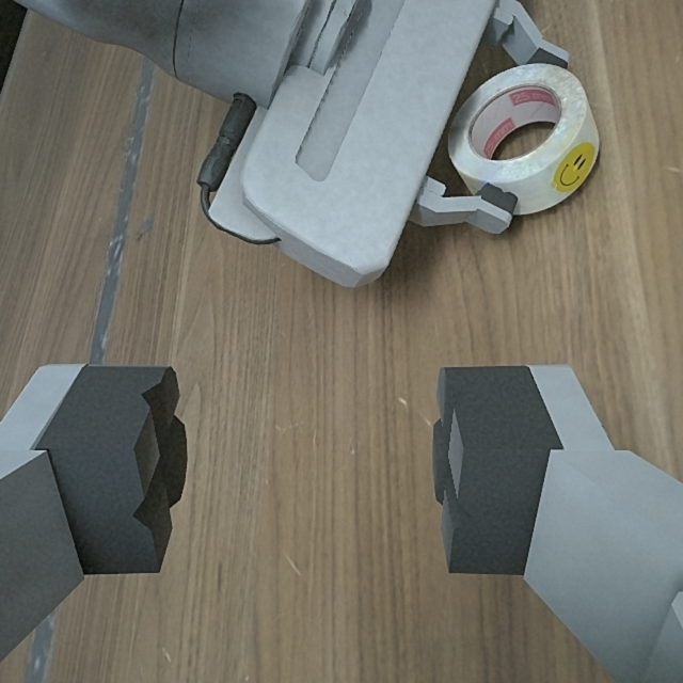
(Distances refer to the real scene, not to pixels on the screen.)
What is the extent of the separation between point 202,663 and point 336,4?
1.041 feet

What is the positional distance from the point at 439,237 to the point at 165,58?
0.526 ft

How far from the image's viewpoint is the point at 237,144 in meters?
0.300

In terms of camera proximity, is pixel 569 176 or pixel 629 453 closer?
pixel 629 453

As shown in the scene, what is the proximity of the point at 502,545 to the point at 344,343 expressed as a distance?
0.300 meters

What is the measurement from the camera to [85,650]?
1.265 ft

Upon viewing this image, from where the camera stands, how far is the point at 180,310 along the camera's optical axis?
0.455 meters

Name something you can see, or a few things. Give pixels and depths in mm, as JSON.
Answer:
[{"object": "white roll", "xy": [539, 99], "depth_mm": 328}, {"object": "yellow smiley sticker", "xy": [584, 155], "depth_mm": 306}]

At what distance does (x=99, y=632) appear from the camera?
0.385m

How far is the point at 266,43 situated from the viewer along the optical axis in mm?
279

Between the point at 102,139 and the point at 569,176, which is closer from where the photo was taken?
the point at 569,176

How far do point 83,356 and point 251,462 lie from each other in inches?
7.55

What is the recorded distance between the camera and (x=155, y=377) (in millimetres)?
75

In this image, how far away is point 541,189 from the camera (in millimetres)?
310

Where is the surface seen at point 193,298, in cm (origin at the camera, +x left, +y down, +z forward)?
(9.9, -2.9, 45.2)

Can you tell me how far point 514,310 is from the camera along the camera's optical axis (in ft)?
1.057

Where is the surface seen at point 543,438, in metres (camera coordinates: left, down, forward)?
(-0.020, 0.009, 0.065)

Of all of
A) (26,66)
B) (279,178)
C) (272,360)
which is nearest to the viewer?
(279,178)
